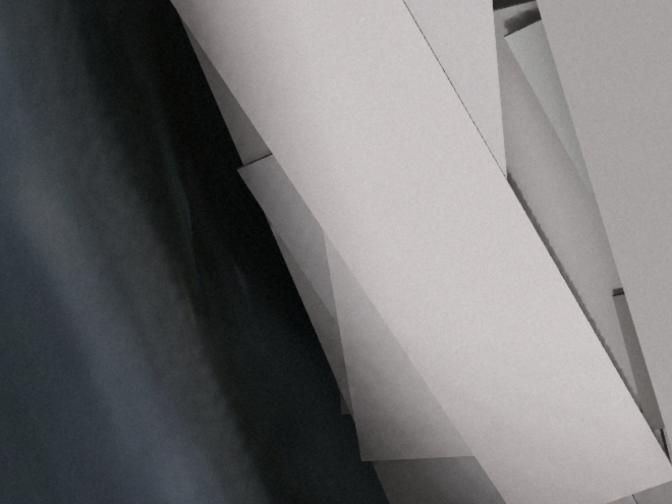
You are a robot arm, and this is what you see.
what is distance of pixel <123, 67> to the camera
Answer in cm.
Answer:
32.4 centimeters
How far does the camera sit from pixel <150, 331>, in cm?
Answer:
27.2 centimeters
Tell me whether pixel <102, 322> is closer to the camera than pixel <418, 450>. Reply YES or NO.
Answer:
YES
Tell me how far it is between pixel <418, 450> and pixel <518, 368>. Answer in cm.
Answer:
3.1 centimeters
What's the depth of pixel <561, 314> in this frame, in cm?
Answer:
30.8 centimeters
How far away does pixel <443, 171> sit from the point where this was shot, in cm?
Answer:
29.2 centimeters
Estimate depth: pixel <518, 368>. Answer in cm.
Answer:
31.7 centimeters
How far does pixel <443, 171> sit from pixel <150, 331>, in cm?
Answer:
6.3 centimeters
